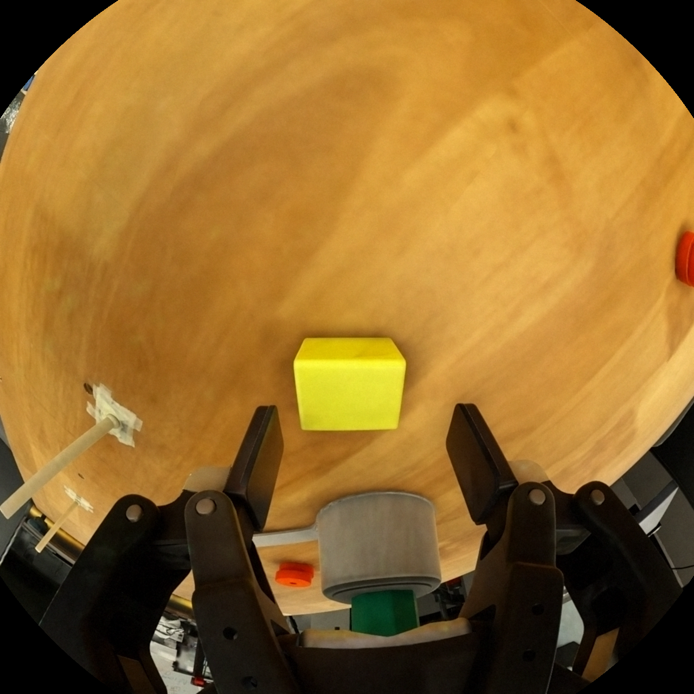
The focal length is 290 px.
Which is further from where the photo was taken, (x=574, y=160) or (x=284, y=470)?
(x=284, y=470)

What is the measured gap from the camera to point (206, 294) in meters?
0.10

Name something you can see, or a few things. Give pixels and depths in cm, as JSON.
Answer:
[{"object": "grey pot", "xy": [372, 552], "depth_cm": 12.7}, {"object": "beige rod", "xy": [71, 450], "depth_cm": 9.6}]

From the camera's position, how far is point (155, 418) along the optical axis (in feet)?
0.44

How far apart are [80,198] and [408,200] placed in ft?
0.47

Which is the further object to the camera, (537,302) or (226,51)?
(537,302)

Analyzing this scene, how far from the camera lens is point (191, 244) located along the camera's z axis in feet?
0.30

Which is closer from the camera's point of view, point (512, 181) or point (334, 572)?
point (512, 181)

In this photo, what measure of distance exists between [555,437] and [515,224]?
141mm

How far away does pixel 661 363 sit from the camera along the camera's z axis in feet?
0.41

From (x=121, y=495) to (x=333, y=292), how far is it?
273 millimetres

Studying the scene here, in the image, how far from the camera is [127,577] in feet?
0.13

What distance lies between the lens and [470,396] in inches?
5.01

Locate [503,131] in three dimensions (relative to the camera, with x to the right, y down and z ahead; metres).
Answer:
(0.058, -0.080, 0.073)

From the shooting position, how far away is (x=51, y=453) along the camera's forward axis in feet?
0.55

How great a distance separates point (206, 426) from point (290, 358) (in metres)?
0.07

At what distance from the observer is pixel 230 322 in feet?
0.35

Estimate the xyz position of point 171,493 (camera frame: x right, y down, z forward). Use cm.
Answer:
(-13.5, 11.3, 17.1)
